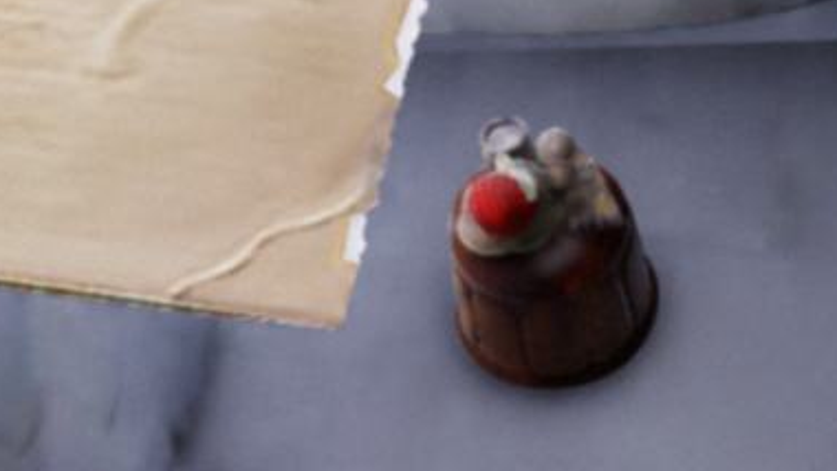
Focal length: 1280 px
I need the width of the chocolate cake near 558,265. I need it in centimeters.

5.5cm

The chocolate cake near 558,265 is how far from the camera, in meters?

0.346m

